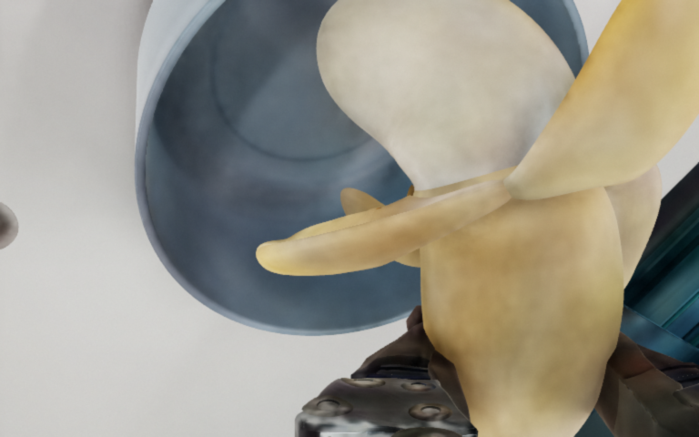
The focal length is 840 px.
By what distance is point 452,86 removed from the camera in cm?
15.7

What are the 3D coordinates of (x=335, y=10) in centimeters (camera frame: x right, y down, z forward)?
(-0.3, -4.2, 17.0)

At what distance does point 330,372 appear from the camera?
1.053ft

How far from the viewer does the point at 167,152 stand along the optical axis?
230 millimetres

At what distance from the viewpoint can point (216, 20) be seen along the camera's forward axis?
22.0cm

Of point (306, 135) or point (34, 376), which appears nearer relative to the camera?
point (306, 135)

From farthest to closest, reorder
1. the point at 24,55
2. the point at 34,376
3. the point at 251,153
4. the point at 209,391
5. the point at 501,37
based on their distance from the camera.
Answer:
the point at 209,391
the point at 34,376
the point at 251,153
the point at 24,55
the point at 501,37

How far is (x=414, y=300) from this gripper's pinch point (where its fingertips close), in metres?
0.04

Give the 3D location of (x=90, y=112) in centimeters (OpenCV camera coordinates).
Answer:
(-7.0, -2.9, 22.8)

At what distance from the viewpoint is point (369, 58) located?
163 millimetres

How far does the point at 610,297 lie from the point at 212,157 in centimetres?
12.6

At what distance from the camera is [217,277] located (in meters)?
0.22

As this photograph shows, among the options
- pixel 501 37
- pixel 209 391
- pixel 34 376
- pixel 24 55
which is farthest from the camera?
pixel 209 391

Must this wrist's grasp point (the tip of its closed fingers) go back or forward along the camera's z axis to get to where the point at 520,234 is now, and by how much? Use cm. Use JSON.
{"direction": "back", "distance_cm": 3.7}

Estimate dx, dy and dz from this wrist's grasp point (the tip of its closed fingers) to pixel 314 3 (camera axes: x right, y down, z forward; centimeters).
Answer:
(-4.5, -8.7, 3.2)

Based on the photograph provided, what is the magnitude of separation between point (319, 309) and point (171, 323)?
0.240ft

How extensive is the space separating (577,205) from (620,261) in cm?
1.7

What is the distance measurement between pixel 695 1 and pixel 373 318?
126 millimetres

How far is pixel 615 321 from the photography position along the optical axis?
0.547 feet

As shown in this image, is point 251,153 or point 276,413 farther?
point 276,413

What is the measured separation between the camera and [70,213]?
0.803ft

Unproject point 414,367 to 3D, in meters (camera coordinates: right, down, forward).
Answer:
(0.013, 0.029, 0.162)

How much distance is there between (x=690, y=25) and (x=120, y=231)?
0.18m

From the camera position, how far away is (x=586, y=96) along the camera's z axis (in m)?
0.13

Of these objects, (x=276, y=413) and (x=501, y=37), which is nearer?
(x=501, y=37)

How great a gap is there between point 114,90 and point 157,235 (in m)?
0.06

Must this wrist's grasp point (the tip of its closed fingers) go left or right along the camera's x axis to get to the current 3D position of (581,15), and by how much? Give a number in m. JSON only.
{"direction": "right", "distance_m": 0.035}
